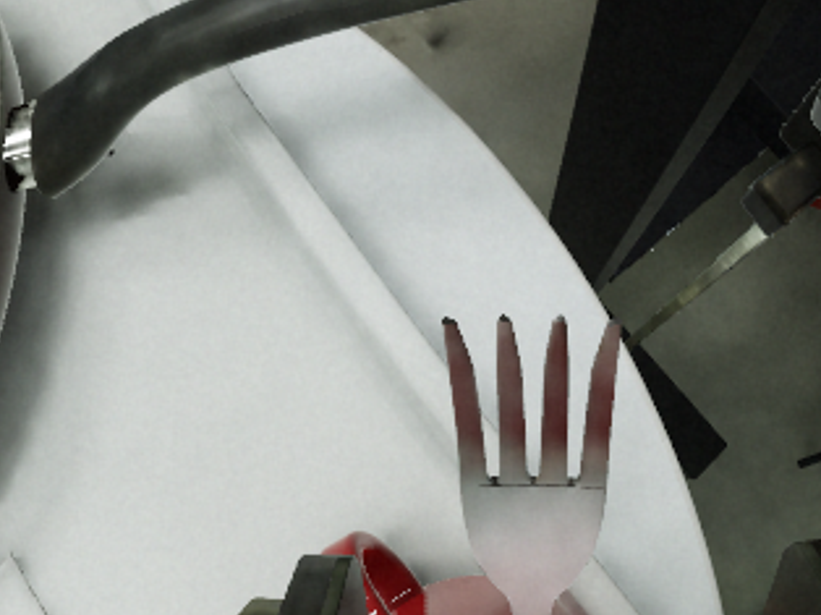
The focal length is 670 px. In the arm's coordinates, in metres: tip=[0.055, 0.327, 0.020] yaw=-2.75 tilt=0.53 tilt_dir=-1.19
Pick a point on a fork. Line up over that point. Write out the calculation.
Fork: pixel (516, 550)
Where the gripper would land: (549, 551)
Gap right in the picture ≈ -0.005 m
Gap up in the picture ≈ 0.000 m
Picture right, in the arm's axes = (cos(yaw), sin(yaw)) = (cos(-2.75), sin(-2.75)) = (-0.924, -0.382)
Picture up, in the arm's axes = (-sin(yaw), cos(yaw)) = (0.382, -0.924)
Move = gap right · picture right + gap up · picture up = -0.005 · (-0.924, -0.382) + 0.000 · (0.382, -0.924) = (0.005, 0.002) m
Target = tip + move = (0.055, 0.327) + (0.005, 0.002) = (0.060, 0.329) m
Distance to move = √(0.005² + 0.002²) = 0.005 m
Lined up to begin with (within 0.02 m)? 0.005 < 0.02, so yes
